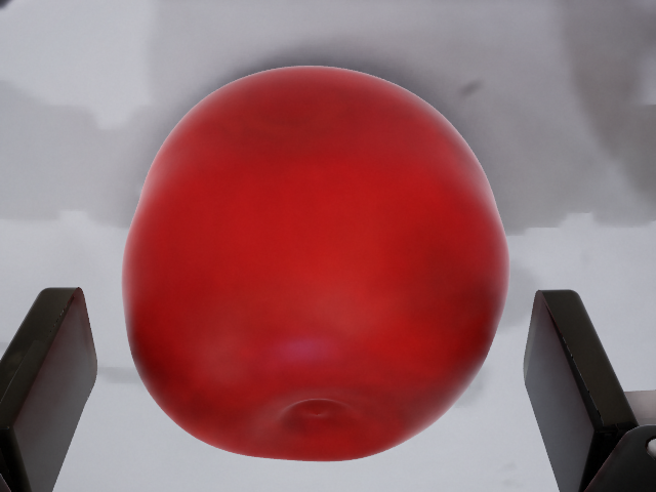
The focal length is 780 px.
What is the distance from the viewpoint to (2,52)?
0.15 meters

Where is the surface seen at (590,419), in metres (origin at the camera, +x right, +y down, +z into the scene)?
(0.039, 0.026, 0.115)

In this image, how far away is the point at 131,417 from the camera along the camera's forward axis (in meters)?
0.26

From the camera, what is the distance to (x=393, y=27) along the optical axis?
149 mm

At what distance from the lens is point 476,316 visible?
13.3 cm

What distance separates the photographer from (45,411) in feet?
0.41

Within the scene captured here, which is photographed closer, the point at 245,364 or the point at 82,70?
the point at 245,364

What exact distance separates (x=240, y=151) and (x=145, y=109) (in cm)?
4.4

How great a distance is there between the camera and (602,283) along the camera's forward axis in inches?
8.06

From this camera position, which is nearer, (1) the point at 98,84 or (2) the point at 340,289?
(2) the point at 340,289

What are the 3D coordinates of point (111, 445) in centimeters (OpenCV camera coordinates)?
(-7.5, 6.9, 27.1)

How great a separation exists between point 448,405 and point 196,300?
4.9cm

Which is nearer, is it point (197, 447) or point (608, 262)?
point (608, 262)

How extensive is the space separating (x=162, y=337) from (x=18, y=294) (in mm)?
98

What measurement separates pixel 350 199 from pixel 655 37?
0.239ft

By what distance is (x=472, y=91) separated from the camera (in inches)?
6.30

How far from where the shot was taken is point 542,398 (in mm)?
140
